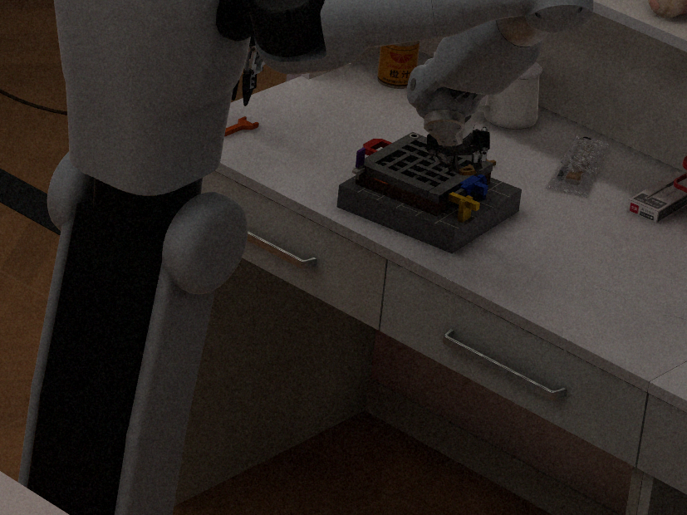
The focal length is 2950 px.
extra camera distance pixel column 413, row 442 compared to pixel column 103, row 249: 4 ft
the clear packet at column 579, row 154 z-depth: 16 ft
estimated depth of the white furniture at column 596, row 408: 14 ft
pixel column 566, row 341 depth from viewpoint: 14 ft
